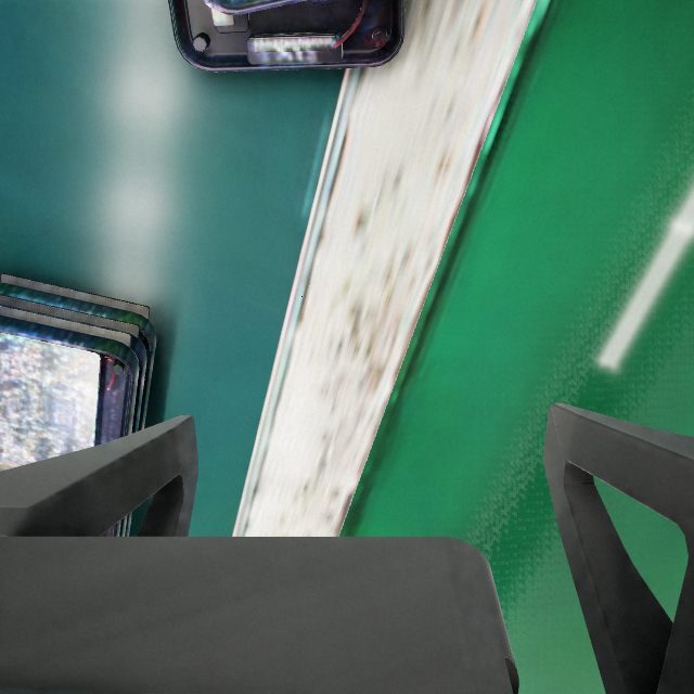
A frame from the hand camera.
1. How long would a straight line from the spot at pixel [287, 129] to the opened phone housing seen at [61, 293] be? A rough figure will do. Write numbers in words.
nine centimetres
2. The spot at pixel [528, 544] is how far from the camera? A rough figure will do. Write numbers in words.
thirty centimetres
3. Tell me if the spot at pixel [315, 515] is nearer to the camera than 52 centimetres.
yes
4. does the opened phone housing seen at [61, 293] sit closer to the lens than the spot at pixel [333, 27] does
no
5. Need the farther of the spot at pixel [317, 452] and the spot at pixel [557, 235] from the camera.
the spot at pixel [317, 452]
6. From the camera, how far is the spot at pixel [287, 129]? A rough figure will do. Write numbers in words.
twenty centimetres
